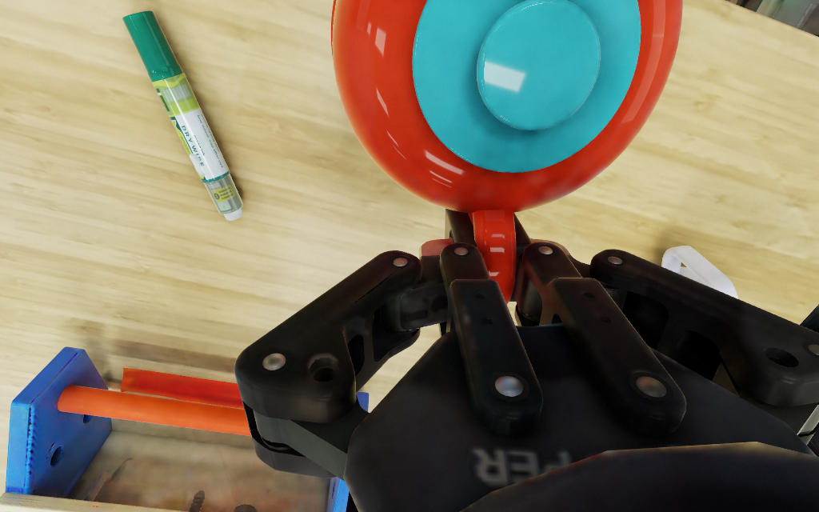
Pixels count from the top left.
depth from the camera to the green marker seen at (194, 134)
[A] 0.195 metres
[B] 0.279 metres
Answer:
B
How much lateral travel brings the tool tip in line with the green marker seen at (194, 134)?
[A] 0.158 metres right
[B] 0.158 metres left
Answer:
B
